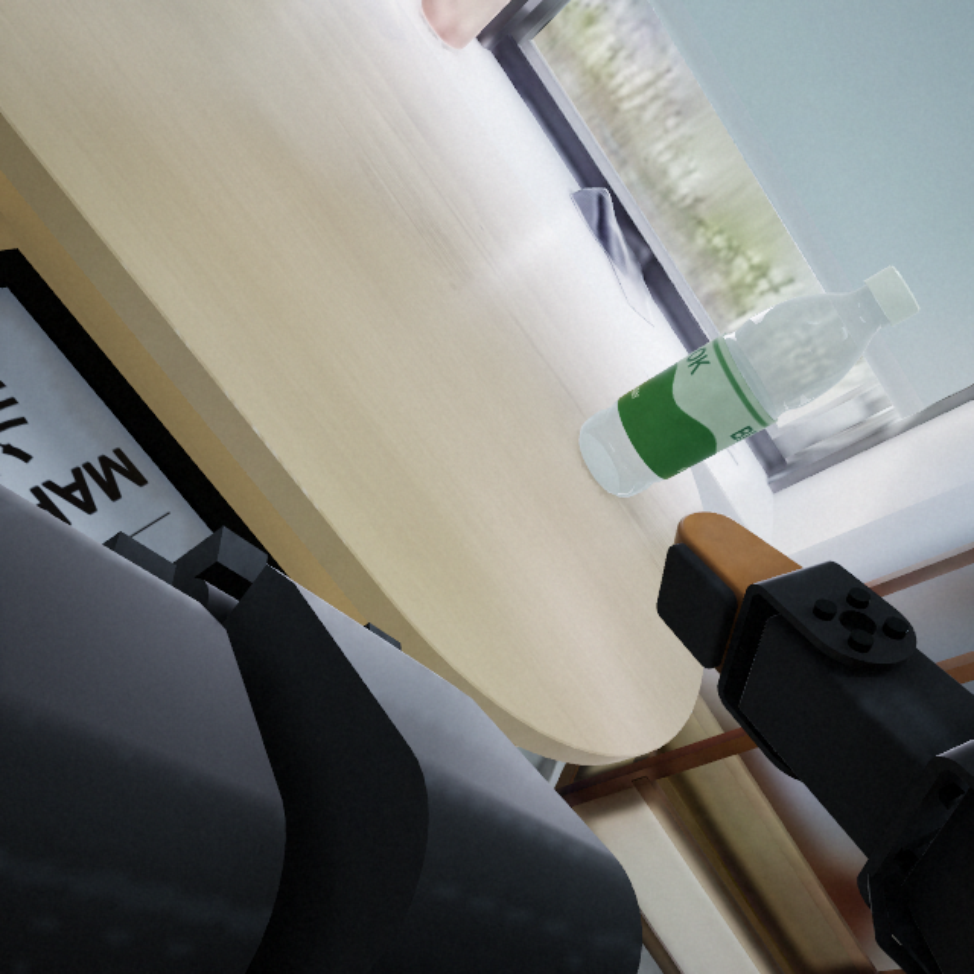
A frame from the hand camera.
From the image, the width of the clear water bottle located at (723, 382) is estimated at 6.1 centimetres.
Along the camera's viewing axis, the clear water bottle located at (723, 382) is 39.8 centimetres out.
